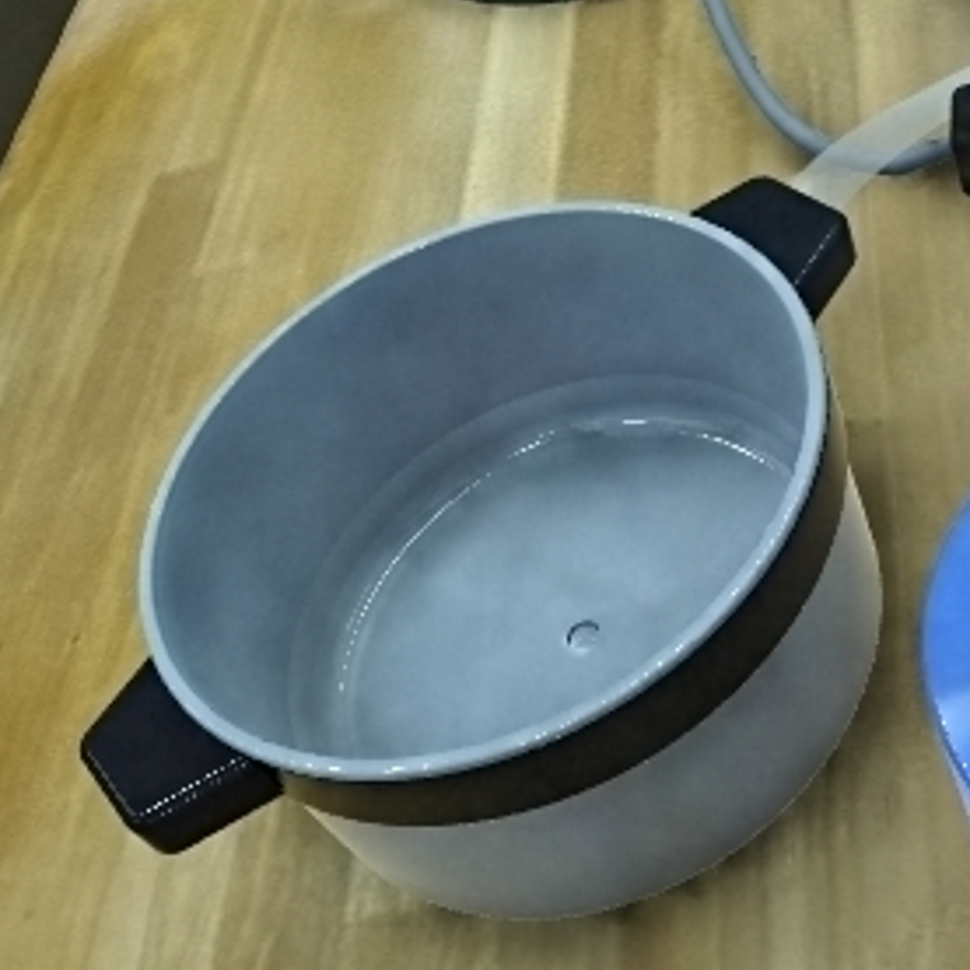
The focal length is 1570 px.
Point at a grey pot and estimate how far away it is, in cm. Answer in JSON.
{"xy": [590, 492], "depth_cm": 33.2}
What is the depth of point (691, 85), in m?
0.418
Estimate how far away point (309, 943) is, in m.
0.288
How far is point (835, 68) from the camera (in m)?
0.403
